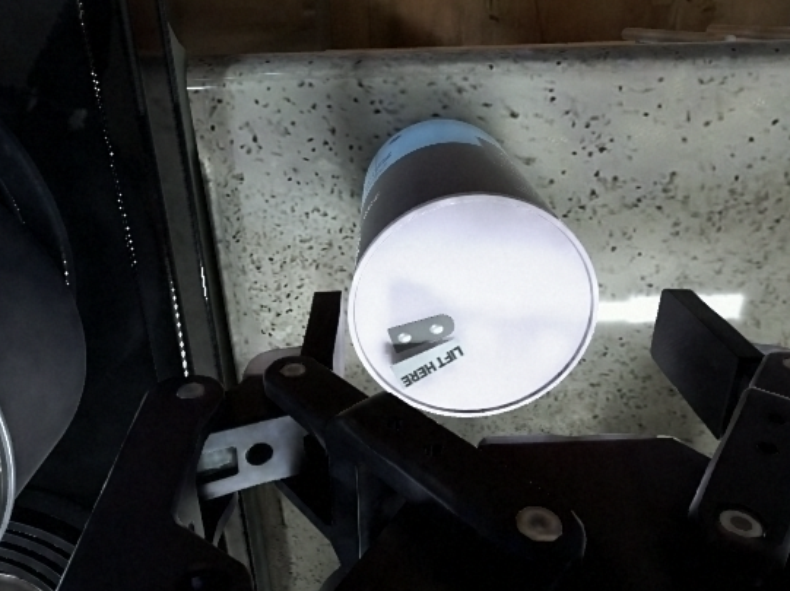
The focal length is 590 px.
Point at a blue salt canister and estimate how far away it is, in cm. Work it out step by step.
Pixel: (447, 324)
Endpoints: (359, 357), (544, 201)
Size in pixels = √((544 − 359)² + (357 − 201)²) = 242 px
Real size ≈ 8.3 cm
Distance = focal length × real size ÷ size in pixels = 590 × 8.3 ÷ 242 = 20.2 cm
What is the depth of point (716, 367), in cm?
13.2
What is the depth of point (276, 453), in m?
0.113
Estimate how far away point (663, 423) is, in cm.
39.5
